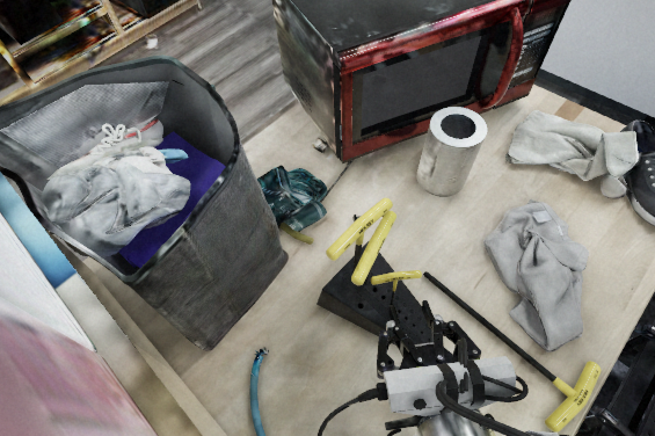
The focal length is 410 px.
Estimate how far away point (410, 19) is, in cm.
71.5
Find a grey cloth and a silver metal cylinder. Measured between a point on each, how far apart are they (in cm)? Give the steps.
Grey cloth: pixel (538, 263), depth ≈ 69.8 cm
Silver metal cylinder: pixel (446, 149), depth ≈ 73.6 cm
Offset in the image plane ≈ 24.5 cm
Depth offset = 73.6 − 69.8 = 3.8 cm
Total distance = √(offset in the image plane² + depth offset²) = √(24.5² + 3.8²) = 24.8 cm
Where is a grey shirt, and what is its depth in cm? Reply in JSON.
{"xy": [103, 200], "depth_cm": 54.1}
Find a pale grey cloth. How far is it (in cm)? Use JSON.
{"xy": [576, 150], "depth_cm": 85.0}
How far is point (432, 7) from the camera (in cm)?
73.1
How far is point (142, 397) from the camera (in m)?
0.359
